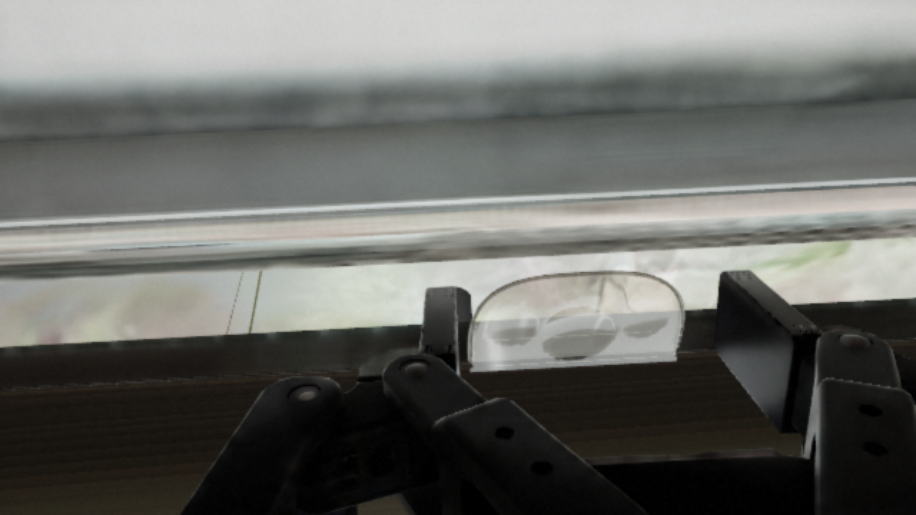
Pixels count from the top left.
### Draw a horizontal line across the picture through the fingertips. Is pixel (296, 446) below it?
yes

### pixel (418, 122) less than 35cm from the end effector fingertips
yes

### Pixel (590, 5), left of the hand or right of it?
right

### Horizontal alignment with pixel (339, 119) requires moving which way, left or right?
left

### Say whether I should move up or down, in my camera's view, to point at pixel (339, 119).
up

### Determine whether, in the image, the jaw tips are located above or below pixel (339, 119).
below

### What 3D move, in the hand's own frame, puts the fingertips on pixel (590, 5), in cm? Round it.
3 right, 7 up, 16 forward

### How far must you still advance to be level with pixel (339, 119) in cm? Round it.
18

